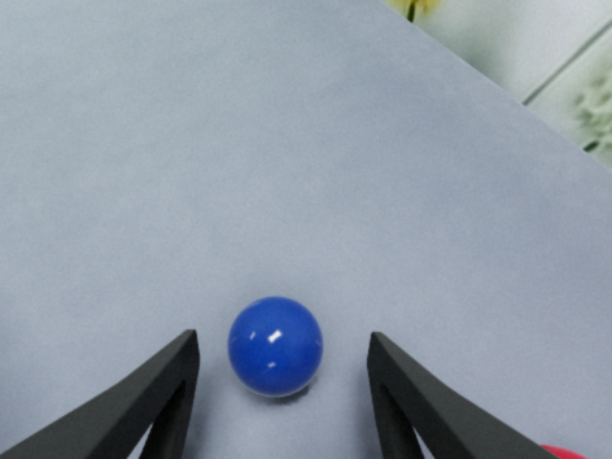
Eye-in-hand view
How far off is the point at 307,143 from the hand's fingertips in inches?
4.5 inches
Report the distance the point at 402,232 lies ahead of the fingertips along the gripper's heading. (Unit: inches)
2.5 inches
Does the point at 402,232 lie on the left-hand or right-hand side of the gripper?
right
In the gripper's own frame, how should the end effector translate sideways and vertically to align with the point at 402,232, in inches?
right: 2.2 inches; up: 0.4 inches
